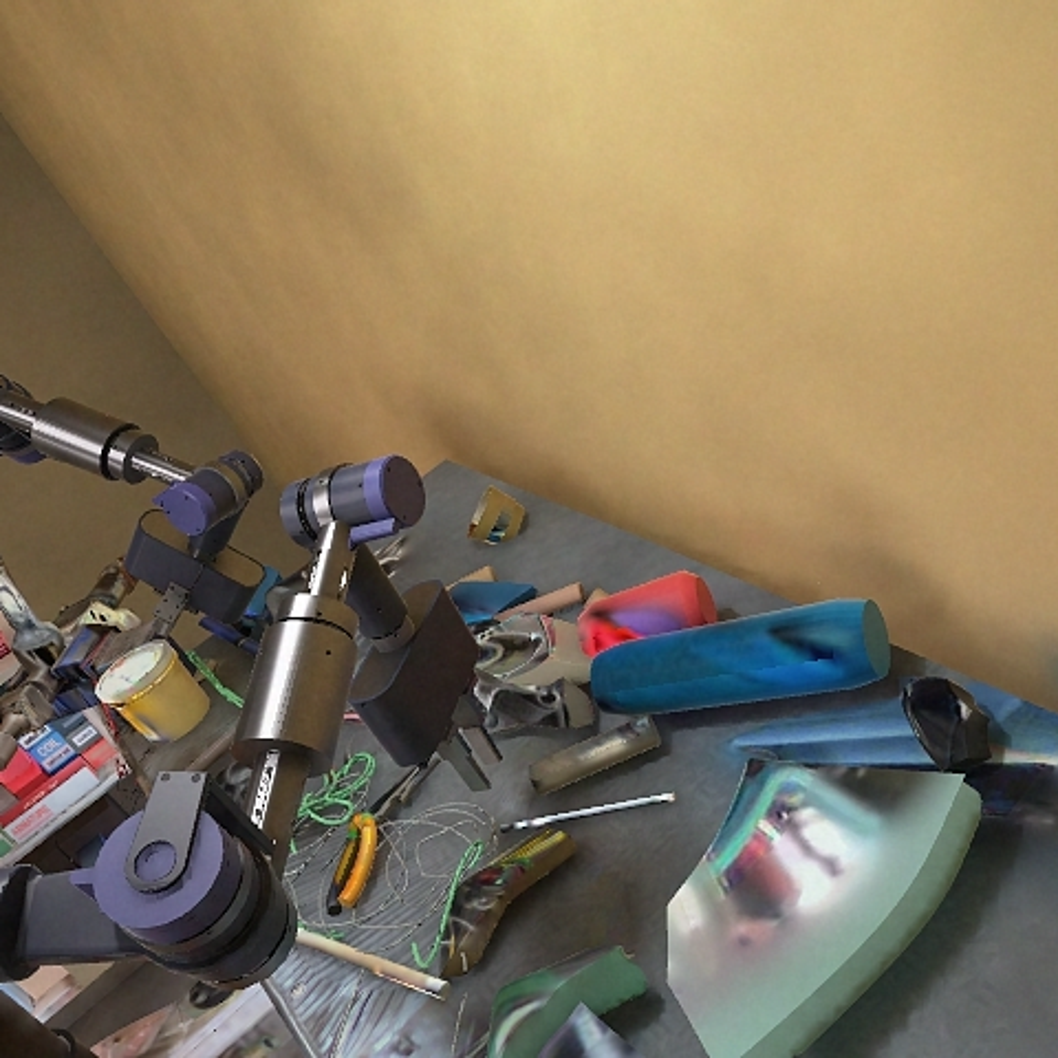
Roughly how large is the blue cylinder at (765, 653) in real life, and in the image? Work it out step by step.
True span ≈ 31.1 cm
Endpoints: (590, 677), (888, 638)
Apparent span = √((888 - 590)² + (677 - 638)²) = 301 px
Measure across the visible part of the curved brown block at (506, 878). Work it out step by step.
True span ≈ 15.2 cm
Endpoints: (440, 955), (550, 828)
Apparent span = √((550 - 440)² + (955 - 828)²) = 168 px
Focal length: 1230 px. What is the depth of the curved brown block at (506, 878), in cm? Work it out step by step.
Distance = focal length × true span / apparent span = 1230 × 15.2 / 168 = 111.3 cm
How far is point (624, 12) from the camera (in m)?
0.97
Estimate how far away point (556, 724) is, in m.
1.32
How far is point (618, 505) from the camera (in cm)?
171.2
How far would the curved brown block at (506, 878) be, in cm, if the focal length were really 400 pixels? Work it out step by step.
Distance = focal length × true span / apparent span = 400 × 15.2 / 168 = 36.2 cm
